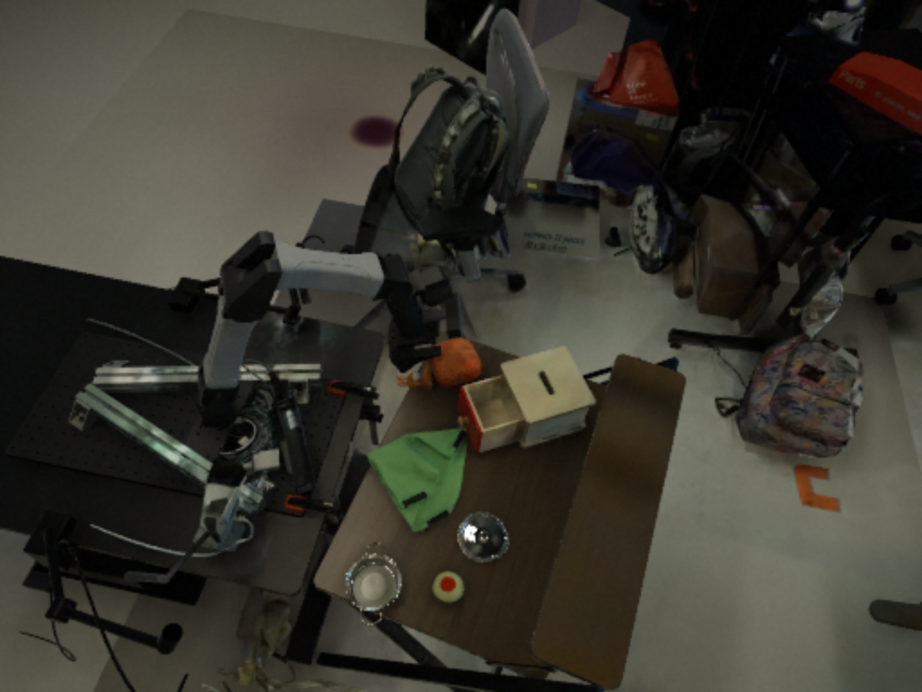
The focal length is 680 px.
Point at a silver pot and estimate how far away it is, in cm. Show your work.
Pixel: (371, 590)
Edges: (356, 605), (392, 561)
Apparent span = sqrt((392 - 356)^2 + (605 - 561)^2) = 57 px
True span: about 9.8 cm
Distance from the camera = focal length * true span / apparent span = 680 * 9.8 / 57 = 116.9 cm
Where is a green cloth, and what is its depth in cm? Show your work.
Pixel: (413, 471)
Edges: (389, 495), (466, 451)
Apparent span = sqrt((466 - 389)^2 + (495 - 451)^2) = 89 px
True span: about 18.3 cm
Distance from the camera = focal length * true span / apparent span = 680 * 18.3 / 89 = 139.8 cm
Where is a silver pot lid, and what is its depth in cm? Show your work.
Pixel: (481, 541)
Edges: (457, 537), (509, 537)
Apparent span = 509 - 457 = 52 px
True span: about 10.0 cm
Distance from the camera = focal length * true span / apparent span = 680 * 10.0 / 52 = 130.8 cm
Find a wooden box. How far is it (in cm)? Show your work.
Pixel: (542, 393)
Edges: (457, 423), (585, 383)
Apparent span = sqrt((585 - 457)^2 + (423 - 383)^2) = 134 px
True span: about 27.2 cm
Distance from the camera = focal length * true span / apparent span = 680 * 27.2 / 134 = 138.0 cm
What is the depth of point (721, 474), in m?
2.199
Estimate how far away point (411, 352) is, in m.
1.310
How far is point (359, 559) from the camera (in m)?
1.229
